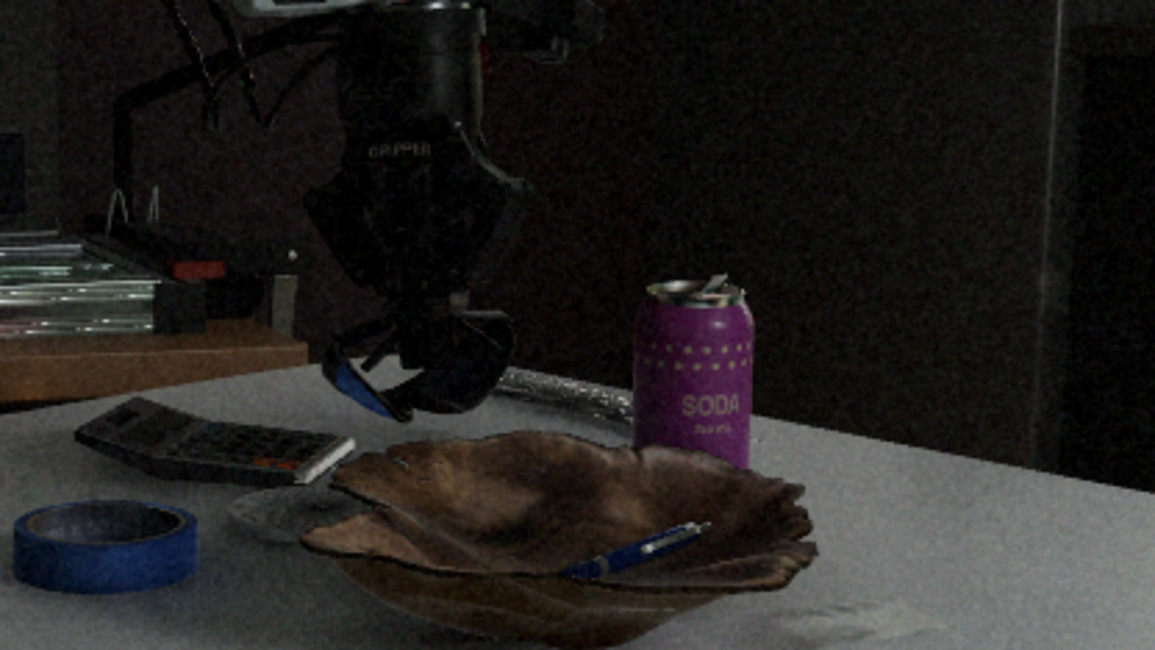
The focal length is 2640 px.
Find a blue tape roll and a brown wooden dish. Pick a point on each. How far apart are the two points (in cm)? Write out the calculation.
Blue tape roll: pixel (134, 548), depth ≈ 128.7 cm
Brown wooden dish: pixel (487, 504), depth ≈ 134.9 cm
Offset across the image ≈ 17.3 cm
Depth offset = 134.9 - 128.7 = 6.2 cm
Distance = sqrt(offset across the image^2 + depth offset^2) = sqrt(17.3^2 + 6.2^2) = 18.4 cm
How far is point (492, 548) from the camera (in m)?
1.312
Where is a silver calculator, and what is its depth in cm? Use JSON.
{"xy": [170, 451], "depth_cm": 151.6}
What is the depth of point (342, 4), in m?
1.295
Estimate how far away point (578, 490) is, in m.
1.375
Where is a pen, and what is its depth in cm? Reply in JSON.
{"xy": [659, 545], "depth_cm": 130.8}
